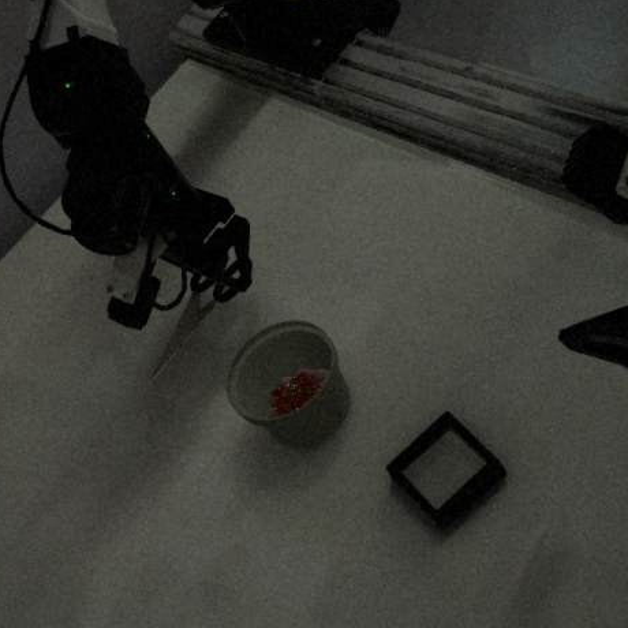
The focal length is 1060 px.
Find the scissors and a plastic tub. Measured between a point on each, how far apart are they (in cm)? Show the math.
Scissors: at (186, 322), depth ≈ 103.4 cm
Plastic tub: at (276, 347), depth ≈ 96.9 cm
Gap across the image ≈ 9.0 cm
Depth gap = 103.4 − 96.9 = 6.5 cm
Distance = √(gap across the image² + depth gap²) = √(9.0² + 6.5²) = 11.1 cm
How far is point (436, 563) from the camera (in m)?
0.830
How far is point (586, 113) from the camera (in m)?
0.998
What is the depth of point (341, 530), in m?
0.883
